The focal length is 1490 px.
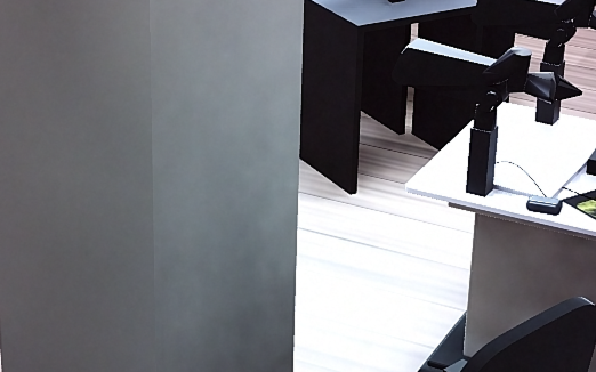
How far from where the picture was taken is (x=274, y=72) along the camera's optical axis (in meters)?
3.131

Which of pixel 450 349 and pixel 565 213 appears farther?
pixel 450 349

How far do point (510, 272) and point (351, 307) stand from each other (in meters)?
0.875

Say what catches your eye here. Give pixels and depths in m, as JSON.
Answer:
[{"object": "mouse", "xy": [540, 202], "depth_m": 4.082}]

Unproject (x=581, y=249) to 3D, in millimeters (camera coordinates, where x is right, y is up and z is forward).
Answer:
(813, -182, 4249)

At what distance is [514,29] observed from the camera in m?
4.601

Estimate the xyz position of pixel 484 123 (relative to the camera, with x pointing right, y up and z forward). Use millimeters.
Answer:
(515, 172, 4098)

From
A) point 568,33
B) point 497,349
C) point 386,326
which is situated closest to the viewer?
point 497,349

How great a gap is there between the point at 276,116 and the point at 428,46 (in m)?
1.038

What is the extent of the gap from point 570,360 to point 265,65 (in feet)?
2.853

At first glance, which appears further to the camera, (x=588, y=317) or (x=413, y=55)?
(x=413, y=55)

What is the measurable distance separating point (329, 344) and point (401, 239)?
81.3 cm

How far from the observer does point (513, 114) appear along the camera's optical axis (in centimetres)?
474.1

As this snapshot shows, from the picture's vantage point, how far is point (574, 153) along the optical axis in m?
4.476

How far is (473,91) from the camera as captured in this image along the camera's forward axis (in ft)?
13.372

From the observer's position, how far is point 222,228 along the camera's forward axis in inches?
121.62

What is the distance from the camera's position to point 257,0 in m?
2.995

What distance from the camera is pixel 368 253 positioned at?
5477 millimetres
